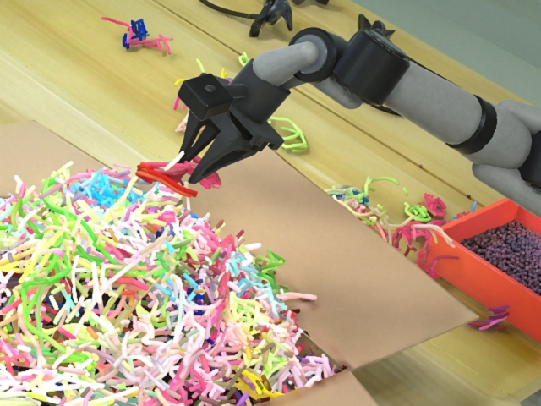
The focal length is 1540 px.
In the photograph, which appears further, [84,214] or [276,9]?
[276,9]

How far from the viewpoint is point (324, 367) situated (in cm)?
167.7

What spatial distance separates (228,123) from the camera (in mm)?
1635

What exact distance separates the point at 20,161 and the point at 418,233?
2.133ft

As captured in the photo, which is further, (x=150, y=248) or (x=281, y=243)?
(x=281, y=243)

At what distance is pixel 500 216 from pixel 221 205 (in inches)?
24.34

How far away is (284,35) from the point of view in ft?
9.23

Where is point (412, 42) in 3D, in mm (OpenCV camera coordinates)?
(270, -303, 2916)

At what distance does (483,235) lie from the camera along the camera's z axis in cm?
231.5

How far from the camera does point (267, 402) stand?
158.7cm

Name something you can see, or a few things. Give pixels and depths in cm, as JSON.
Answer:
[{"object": "purple strands", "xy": [499, 317], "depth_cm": 213.2}]

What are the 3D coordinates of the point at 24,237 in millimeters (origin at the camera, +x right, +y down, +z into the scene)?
(-251, 35, 1571)

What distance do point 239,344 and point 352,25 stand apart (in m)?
1.41

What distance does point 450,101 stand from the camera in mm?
1639

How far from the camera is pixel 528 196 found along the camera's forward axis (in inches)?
67.94

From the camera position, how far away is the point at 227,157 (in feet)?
5.52

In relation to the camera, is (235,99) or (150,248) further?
(235,99)

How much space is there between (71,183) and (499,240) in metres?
0.74
